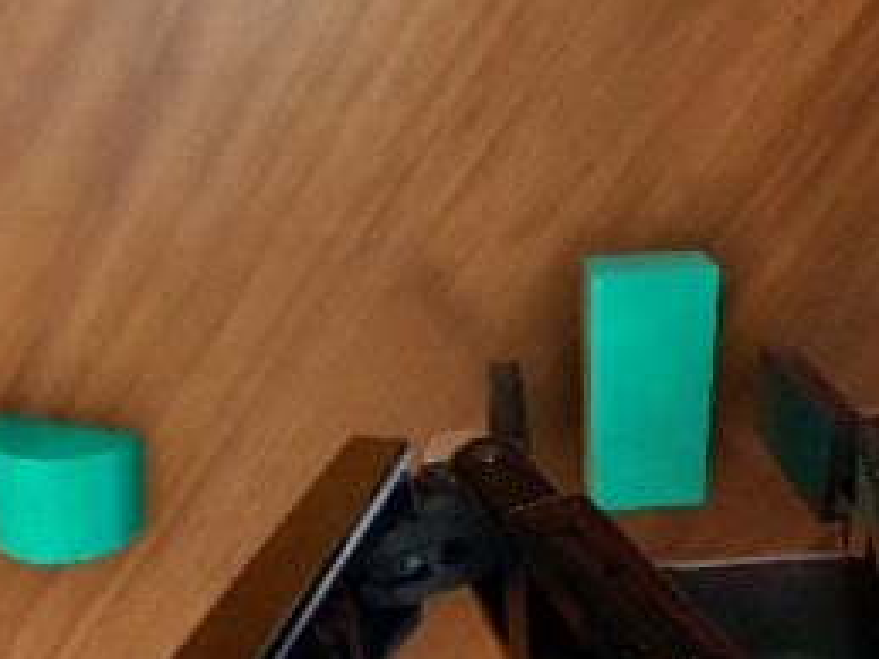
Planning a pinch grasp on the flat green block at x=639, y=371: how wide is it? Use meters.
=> 0.029 m
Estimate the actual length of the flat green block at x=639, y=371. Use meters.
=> 0.062 m
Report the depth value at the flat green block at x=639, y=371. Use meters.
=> 0.167 m
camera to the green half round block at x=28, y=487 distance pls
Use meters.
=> 0.169 m
